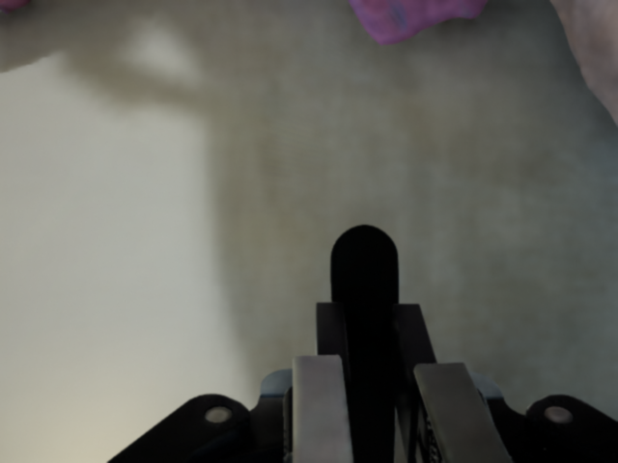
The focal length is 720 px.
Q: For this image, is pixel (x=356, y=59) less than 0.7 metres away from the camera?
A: Yep.
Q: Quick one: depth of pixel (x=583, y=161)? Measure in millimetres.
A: Looks like 274 millimetres.
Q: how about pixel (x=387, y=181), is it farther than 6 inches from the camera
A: Yep.
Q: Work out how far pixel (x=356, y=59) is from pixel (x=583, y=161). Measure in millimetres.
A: It's about 97 millimetres.
